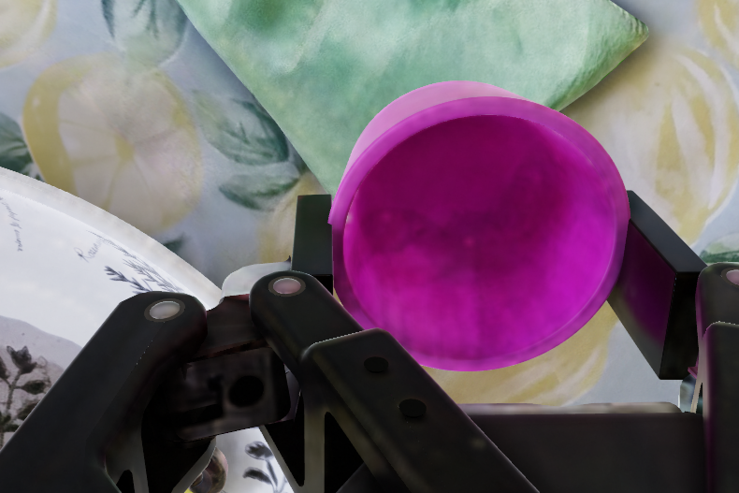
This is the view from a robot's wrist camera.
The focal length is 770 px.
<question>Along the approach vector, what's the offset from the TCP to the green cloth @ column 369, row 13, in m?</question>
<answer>Estimated 0.112 m.</answer>
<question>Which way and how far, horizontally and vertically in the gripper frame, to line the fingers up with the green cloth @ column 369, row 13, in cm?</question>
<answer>The gripper should go 1.4 cm to the left and 2.8 cm up.</answer>
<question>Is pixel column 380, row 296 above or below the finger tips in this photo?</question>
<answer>Pixel column 380, row 296 appears below the finger tips in the photo.</answer>
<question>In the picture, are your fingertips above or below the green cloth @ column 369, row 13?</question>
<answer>In the picture, the fingertips are below the green cloth @ column 369, row 13.</answer>
